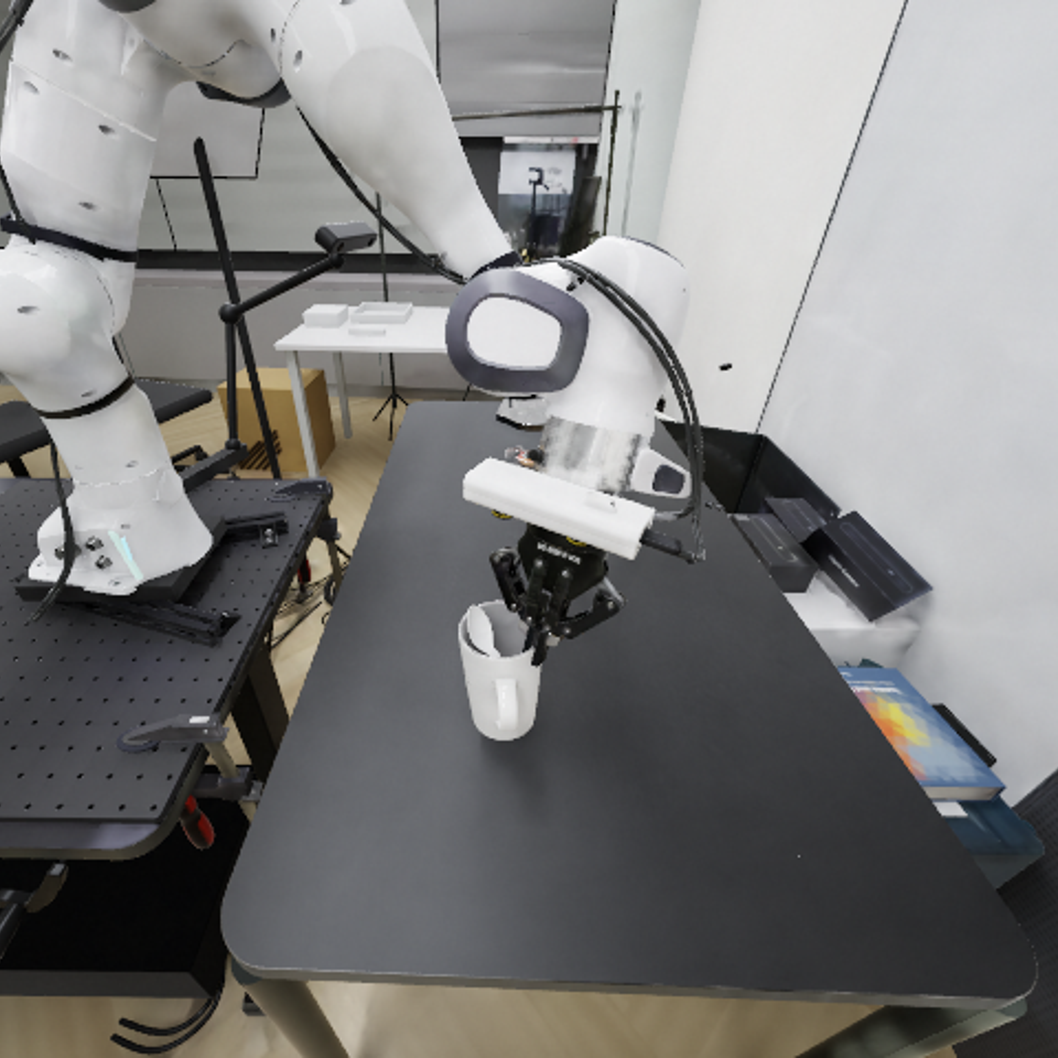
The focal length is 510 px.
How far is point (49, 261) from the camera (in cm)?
48.6
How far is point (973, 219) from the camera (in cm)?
94.4
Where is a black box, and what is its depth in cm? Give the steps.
Pixel: (856, 560)
Opposite edges: (842, 590), (888, 544)
Span in the image = √((888 − 842)² + (590 − 544)²) = 65 px
Real span ≈ 12.6 cm
Depth = focal length × real span ÷ span in the image = 510 × 12.6 ÷ 65 = 98.9 cm
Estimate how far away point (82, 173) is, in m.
0.461
